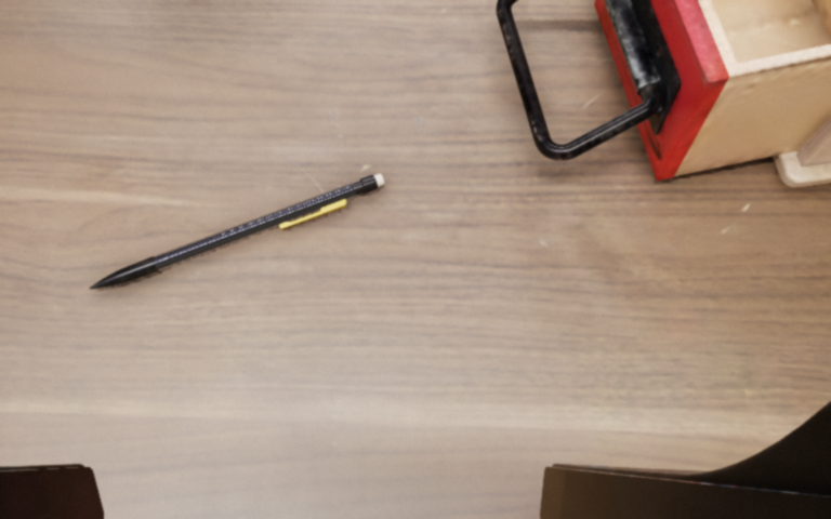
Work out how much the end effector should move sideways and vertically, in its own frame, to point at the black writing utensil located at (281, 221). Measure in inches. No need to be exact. left: 2 inches and down: 3 inches
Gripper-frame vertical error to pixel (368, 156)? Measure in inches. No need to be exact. down: 2 inches
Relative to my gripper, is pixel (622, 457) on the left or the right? right
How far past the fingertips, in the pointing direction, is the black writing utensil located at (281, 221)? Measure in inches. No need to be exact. 10 inches
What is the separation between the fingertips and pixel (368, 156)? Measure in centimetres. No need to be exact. 30 centimetres
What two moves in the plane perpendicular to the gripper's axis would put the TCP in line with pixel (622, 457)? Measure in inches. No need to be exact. right: 4 inches and down: 6 inches
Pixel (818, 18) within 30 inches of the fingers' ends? yep
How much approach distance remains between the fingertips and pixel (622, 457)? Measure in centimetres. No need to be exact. 18 centimetres
